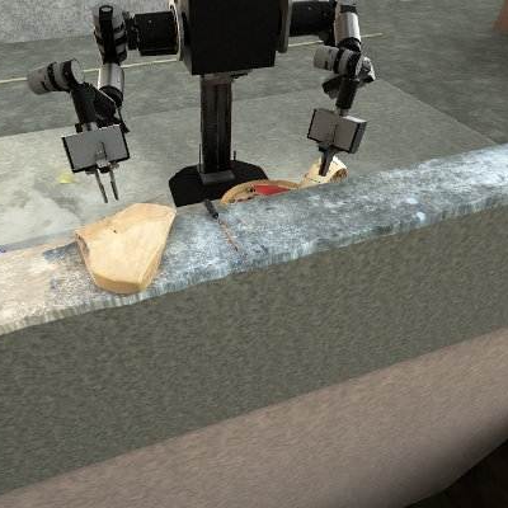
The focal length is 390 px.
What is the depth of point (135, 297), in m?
0.963
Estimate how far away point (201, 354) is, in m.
1.225
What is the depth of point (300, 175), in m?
2.689
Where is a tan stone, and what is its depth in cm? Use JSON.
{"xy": [130, 258], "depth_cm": 95.3}
